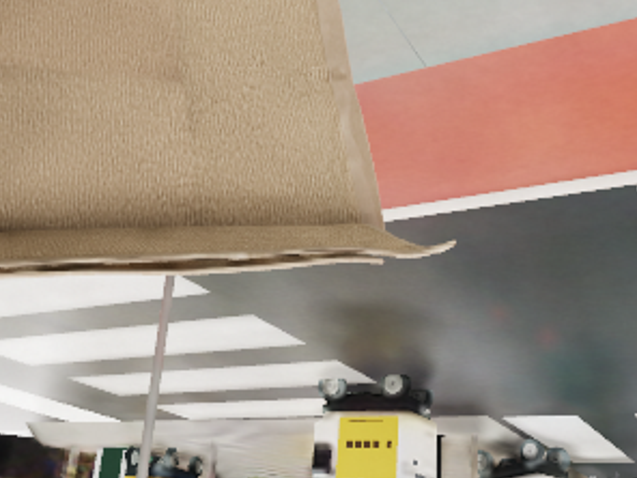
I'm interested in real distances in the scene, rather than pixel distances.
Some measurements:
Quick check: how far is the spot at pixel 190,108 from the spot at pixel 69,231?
9.5cm
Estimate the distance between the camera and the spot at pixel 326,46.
49.3cm
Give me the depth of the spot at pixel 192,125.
44.8cm
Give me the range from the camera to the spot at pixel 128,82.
44.1cm
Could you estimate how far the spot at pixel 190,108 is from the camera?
45.2cm
